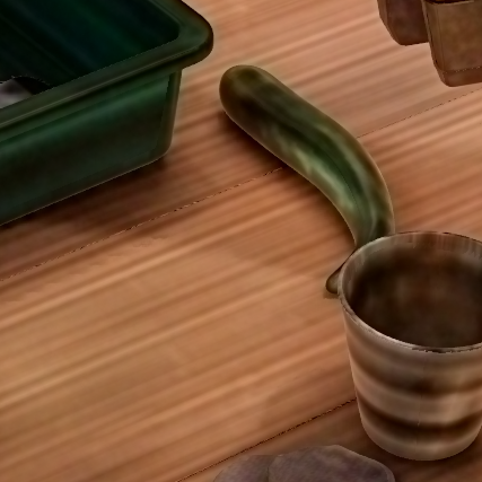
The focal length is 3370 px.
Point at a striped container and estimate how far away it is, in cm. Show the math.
Position in the image: (436, 300)
Endpoints: (423, 230), (461, 450)
Size in the image = √((461 - 423)² + (450 - 230)²) = 223 px
Real size ≈ 9.3 cm
Distance from the camera = focal length × real size / size in the image = 3370 × 9.3 / 223 = 140.5 cm
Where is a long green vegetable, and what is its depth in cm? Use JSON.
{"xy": [338, 174], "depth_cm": 152.6}
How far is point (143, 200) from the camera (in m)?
1.533
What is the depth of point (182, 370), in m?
1.438
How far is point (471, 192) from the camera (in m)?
1.560
